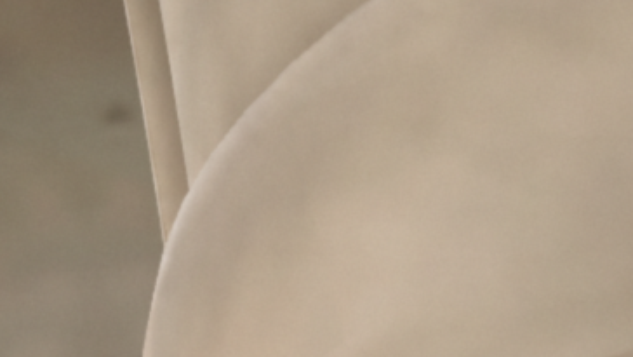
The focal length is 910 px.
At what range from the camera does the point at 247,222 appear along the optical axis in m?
0.042

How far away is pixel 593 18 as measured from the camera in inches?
1.29

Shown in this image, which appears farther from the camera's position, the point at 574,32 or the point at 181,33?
the point at 181,33

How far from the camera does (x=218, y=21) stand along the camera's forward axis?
2.32 inches

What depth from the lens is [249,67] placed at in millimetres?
55

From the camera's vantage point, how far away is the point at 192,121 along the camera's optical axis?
0.065m

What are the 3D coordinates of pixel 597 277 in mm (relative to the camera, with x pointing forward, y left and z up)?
(30, -9, -3)

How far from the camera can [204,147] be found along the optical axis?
0.203 ft

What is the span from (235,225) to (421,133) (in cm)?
1.2

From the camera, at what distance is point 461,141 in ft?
0.112

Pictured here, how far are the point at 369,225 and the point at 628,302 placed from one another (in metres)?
0.010

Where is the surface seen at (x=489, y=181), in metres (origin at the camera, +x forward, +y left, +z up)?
(0.033, -0.006, 0.000)

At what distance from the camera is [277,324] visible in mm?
39

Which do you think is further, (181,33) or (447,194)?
(181,33)

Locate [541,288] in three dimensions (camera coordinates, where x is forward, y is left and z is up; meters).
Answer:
(0.031, -0.008, -0.004)

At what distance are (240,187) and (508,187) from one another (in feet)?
0.049

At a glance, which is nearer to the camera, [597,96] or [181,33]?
[597,96]

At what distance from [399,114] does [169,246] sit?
0.020m

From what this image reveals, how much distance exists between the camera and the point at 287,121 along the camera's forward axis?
0.041 metres
